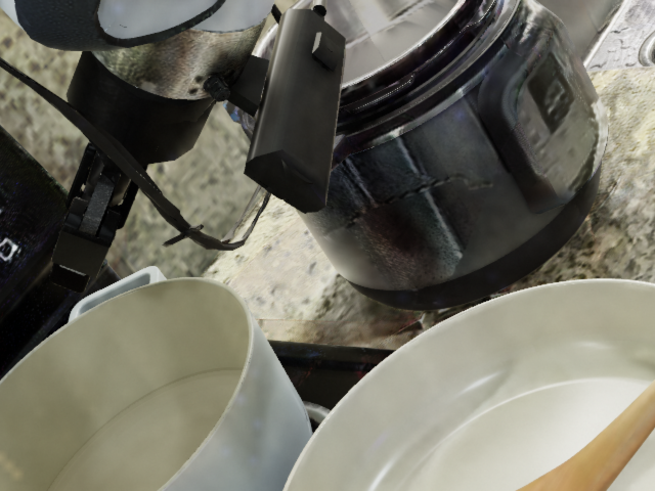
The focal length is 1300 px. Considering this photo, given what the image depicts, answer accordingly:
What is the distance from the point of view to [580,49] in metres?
1.495

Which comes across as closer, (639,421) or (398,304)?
(639,421)

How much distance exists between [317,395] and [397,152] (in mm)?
182

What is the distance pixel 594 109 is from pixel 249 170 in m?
0.431

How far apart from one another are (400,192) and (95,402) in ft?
0.897

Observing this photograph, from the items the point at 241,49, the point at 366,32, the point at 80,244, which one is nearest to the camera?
the point at 241,49

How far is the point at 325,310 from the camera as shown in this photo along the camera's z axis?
1107mm

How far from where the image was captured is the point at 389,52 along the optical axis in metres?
1.111

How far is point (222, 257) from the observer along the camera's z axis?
1.261 metres

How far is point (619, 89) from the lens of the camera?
1.138 m

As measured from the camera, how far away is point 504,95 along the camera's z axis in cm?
91.4

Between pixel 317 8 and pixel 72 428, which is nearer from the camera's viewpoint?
pixel 317 8

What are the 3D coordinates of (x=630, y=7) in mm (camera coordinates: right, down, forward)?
(359, -282, 1543)

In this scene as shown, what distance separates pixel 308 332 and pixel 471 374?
294mm

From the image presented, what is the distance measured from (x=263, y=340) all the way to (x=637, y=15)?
0.874 metres

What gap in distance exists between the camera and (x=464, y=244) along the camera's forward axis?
0.966 meters

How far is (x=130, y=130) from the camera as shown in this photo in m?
0.660

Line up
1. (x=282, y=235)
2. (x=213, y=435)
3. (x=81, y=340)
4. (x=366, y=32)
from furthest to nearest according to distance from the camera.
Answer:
(x=282, y=235) > (x=366, y=32) > (x=81, y=340) > (x=213, y=435)

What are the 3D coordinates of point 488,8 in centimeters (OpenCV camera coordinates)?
(11.5, -16.9, 92.7)

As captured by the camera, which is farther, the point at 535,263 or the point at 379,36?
the point at 379,36

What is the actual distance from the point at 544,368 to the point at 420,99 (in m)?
0.219

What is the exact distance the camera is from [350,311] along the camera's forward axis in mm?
1088

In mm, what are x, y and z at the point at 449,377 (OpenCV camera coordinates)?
(77, 84, 820)
